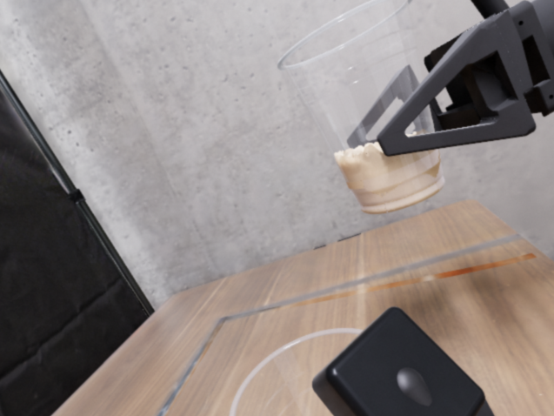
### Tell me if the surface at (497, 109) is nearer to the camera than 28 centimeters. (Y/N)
Y

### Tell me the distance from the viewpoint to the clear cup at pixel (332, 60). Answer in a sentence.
From the lens, the clear cup at pixel (332, 60) is about 21.6 centimeters away.

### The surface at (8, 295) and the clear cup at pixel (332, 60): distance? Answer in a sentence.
Taking depth into account, the surface at (8, 295) and the clear cup at pixel (332, 60) are 66.5 centimeters apart.

